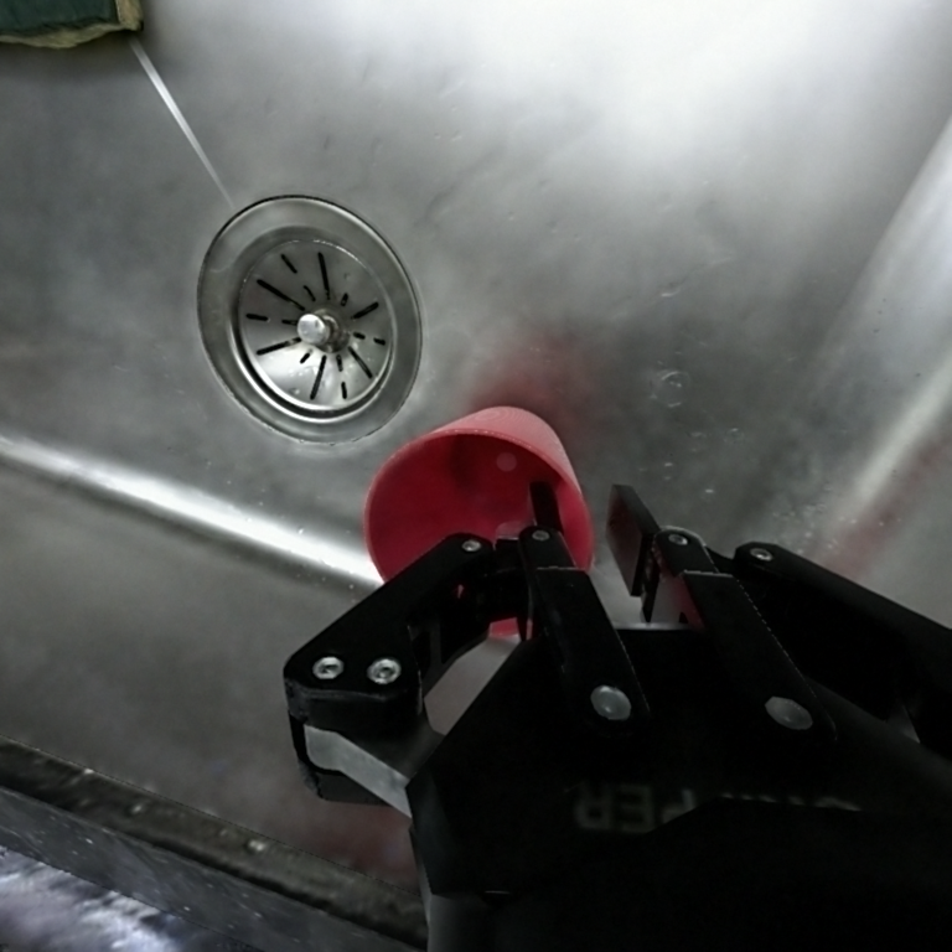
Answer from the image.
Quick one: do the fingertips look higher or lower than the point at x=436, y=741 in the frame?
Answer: Higher.
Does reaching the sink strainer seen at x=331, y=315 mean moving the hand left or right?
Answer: Left.
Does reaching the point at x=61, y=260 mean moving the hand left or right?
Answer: Left.
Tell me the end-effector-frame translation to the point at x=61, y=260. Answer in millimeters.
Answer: Left: 244 millimeters, up: 85 millimeters, forward: 97 millimeters.
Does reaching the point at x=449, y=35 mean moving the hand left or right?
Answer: Left.
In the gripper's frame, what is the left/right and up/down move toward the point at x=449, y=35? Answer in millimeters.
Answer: Left: 48 millimeters, up: 161 millimeters.
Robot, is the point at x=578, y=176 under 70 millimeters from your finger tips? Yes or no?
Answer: No.
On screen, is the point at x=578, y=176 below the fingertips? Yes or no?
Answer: No.
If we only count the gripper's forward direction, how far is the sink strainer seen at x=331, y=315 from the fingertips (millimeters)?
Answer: About 106 millimeters.
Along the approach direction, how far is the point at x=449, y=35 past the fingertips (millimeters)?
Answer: About 73 millimeters.
